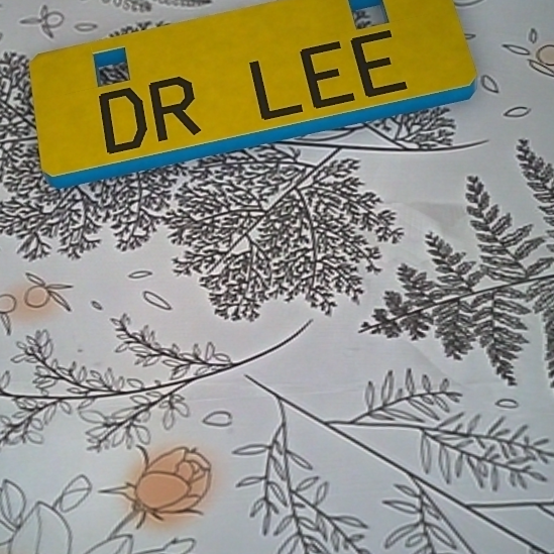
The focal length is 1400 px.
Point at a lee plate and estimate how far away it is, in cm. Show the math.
Location: (217, 70)
Endpoints: (35, 123), (463, 30)
Size in the image = √((463 − 35)² + (123 − 30)²) = 438 px
Actual size ≈ 12.4 cm
Depth = focal length × actual size / size in the image = 1400 × 12.4 / 438 = 39.6 cm
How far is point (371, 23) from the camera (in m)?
0.411
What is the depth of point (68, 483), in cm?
35.1
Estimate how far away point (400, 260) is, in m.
0.370
